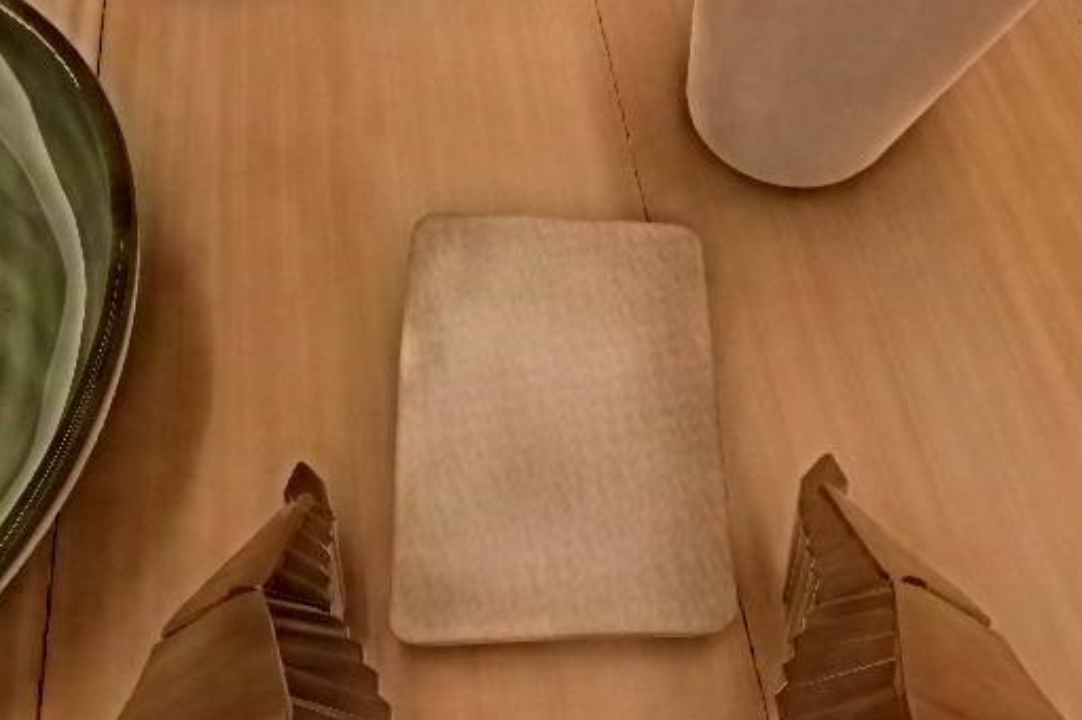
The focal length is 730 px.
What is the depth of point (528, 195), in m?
0.209
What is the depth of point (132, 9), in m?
0.234
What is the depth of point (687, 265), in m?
0.173
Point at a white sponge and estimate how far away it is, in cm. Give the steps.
Position in the image: (532, 369)
Edges: (564, 218), (564, 639)
Apparent size = 639 - 218 = 421 px
Physical size ≈ 9.6 cm
Distance from the camera = focal length · physical size / apparent size = 730 · 9.6 / 421 = 16.6 cm
